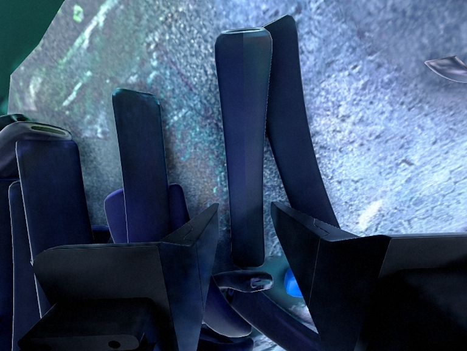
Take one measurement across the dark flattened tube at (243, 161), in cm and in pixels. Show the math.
Physical span ≈ 13.5 cm
Endpoints: (243, 28), (243, 266)
Apparent span = 266 − 28 = 238 px
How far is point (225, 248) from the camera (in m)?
0.132
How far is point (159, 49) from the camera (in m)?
0.091
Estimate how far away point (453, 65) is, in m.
0.077
